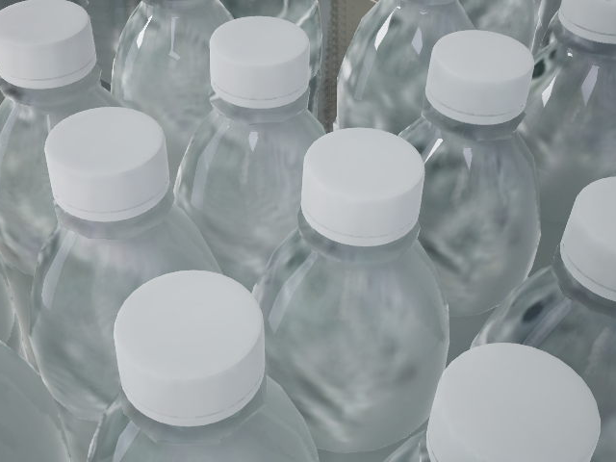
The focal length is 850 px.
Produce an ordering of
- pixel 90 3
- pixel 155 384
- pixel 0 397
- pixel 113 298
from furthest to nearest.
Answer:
pixel 90 3 > pixel 113 298 > pixel 0 397 > pixel 155 384

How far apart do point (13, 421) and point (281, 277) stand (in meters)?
0.07

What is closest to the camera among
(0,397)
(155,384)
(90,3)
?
(155,384)

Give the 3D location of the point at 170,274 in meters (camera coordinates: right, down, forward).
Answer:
(-0.027, 0.009, 0.168)

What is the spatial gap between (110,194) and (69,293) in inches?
1.24

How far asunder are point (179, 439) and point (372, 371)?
0.206 feet

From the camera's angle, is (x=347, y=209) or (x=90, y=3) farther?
(x=90, y=3)

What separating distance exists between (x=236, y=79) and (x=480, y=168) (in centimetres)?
7.3

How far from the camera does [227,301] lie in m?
0.16

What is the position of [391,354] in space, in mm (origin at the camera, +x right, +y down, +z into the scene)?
(20, 30, 209)

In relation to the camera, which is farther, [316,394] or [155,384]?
[316,394]

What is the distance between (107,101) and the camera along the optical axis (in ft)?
0.85

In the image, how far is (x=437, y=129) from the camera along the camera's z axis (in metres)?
0.24

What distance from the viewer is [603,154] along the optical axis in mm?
283

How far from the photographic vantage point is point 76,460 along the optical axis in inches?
9.90

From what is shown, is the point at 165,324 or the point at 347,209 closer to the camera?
the point at 165,324

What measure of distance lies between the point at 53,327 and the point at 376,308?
8.2cm

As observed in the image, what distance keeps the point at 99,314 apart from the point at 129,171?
1.55 inches

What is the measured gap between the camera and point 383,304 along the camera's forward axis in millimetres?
205

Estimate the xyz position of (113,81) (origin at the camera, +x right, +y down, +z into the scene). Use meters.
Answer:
(-0.071, -0.055, 0.310)

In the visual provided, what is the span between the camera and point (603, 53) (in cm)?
27.1

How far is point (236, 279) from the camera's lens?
264 millimetres

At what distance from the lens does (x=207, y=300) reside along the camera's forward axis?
0.16m
